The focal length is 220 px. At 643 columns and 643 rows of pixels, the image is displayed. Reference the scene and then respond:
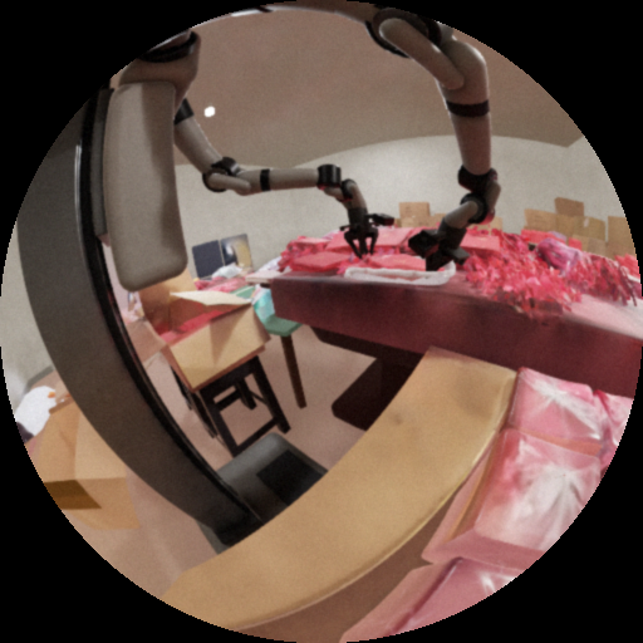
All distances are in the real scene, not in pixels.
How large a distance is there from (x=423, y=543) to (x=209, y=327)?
74.8 centimetres

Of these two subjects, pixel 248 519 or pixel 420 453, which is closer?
pixel 420 453

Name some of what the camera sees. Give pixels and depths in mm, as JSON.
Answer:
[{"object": "white container", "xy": [450, 266], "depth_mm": 492}]

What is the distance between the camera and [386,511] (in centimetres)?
14.8

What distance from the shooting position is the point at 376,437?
9.54 inches

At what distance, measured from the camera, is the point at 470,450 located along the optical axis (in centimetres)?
18.5

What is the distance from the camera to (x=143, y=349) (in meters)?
0.589

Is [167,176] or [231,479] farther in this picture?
[231,479]

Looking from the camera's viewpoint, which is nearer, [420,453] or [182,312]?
[420,453]

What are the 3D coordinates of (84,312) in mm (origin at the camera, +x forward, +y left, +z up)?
(151, 274, 11)

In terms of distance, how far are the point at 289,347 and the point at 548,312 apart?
0.932 metres

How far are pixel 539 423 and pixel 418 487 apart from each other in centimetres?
17.2

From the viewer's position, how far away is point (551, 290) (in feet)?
0.823

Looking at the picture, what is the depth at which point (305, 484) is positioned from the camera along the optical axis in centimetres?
55.3

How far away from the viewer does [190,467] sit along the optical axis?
27.9cm

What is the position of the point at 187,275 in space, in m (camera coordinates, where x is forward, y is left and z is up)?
(1.060, 0.742, 0.254)

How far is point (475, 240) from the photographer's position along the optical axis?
506 mm

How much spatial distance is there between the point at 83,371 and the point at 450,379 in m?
0.521
